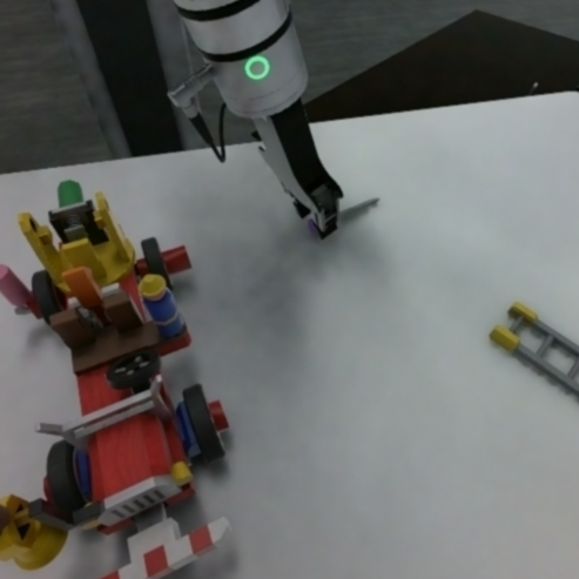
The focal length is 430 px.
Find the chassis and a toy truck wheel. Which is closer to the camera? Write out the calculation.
Chassis: at (147, 473), depth: about 21.0 cm
Toy truck wheel: at (199, 417), depth: about 24.9 cm
Depths: 21.0 < 24.9
Answer: chassis
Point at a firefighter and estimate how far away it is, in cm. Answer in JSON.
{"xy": [166, 318], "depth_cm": 26.5}
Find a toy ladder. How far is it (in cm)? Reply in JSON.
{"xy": [537, 361], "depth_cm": 31.3}
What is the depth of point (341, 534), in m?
0.253
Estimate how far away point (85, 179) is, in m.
0.459
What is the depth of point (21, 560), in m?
0.192
